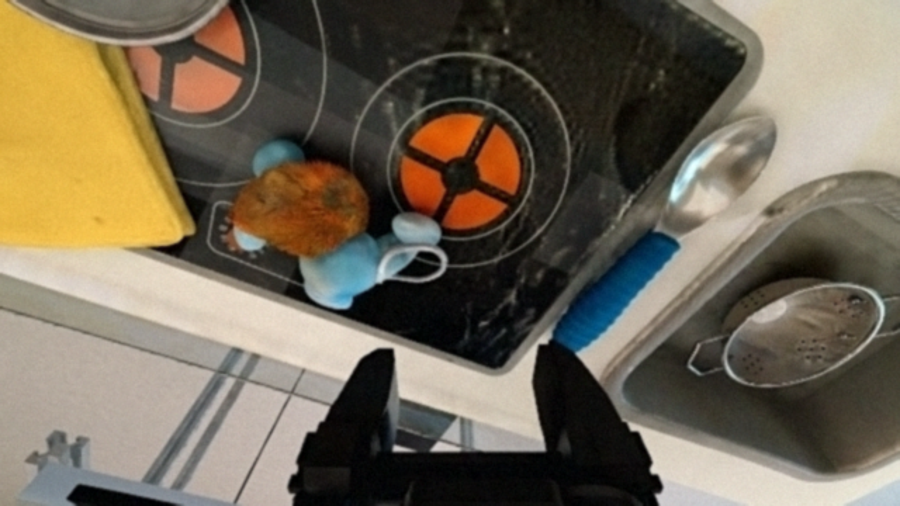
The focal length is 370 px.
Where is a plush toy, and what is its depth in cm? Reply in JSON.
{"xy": [276, 201], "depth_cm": 13.0}
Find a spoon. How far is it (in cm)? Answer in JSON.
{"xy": [743, 163], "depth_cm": 15.5}
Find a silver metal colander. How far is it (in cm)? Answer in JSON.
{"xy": [800, 312], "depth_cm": 28.3}
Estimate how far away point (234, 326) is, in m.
0.206
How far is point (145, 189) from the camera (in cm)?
15.3
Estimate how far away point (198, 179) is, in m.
0.157
